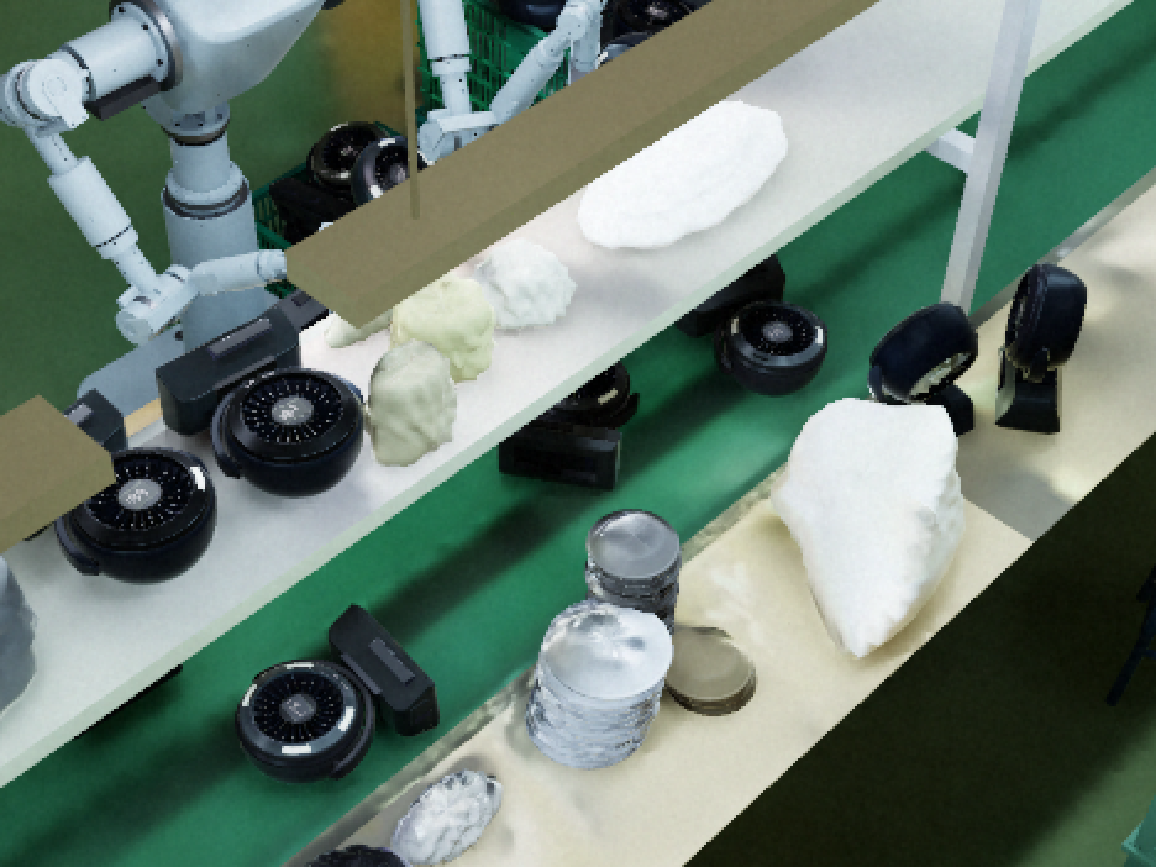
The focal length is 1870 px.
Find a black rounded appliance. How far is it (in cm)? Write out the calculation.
Position in the image: (272, 724)
Endpoints: (257, 768), (408, 654)
Apparent size = √((408 - 257)² + (768 - 654)²) = 189 px
Real size ≈ 27.0 cm
Depth = focal length · real size / apparent size = 1870 · 27.0 / 189 = 267.1 cm
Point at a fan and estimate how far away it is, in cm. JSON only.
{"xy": [223, 381], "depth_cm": 248.0}
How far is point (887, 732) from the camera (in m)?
3.714
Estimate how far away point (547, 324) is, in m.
2.700
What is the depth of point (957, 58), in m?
3.215
